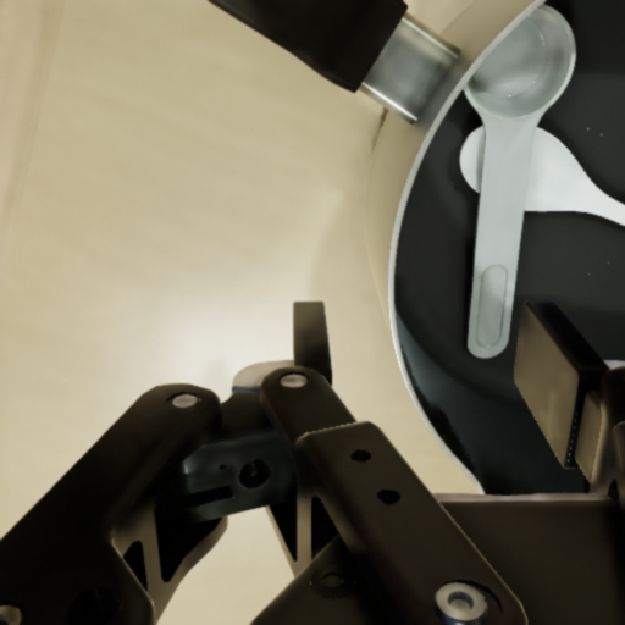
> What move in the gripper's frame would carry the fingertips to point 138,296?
10.0cm left; 4.4cm down; 13.6cm forward.
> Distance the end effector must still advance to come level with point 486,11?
8.5cm.
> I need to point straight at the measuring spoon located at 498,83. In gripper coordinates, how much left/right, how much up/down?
4.9cm right; 4.6cm up.
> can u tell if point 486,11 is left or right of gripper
Right.
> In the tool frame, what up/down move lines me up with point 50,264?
2.9cm down.
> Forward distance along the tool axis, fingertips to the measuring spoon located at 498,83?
13.0cm.
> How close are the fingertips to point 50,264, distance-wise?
19.6cm.
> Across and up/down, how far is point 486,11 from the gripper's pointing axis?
3.1cm right; 7.2cm up.
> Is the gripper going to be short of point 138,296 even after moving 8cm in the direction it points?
Yes.
